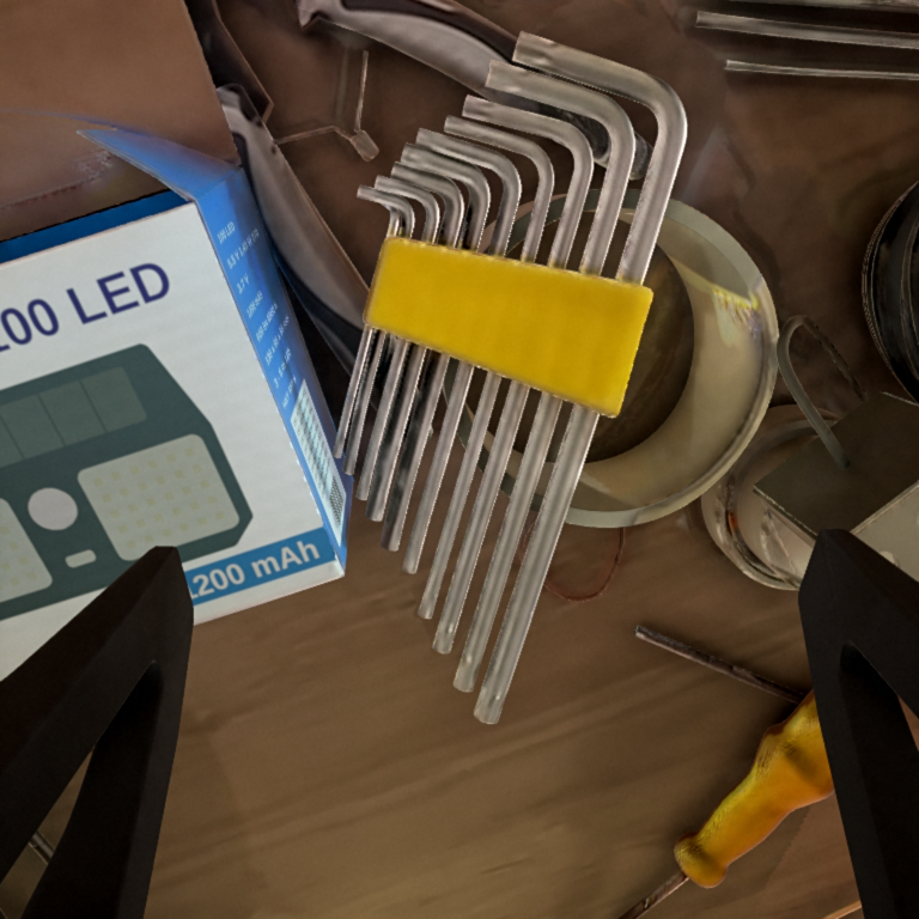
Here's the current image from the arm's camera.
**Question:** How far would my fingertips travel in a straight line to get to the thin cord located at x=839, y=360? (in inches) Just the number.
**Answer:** 7.6

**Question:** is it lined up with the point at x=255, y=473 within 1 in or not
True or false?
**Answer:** False.

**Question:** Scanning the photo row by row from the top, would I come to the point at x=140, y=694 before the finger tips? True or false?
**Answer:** False.

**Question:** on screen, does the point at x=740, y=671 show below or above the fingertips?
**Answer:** Below.

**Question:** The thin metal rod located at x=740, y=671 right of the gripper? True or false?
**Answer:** True.

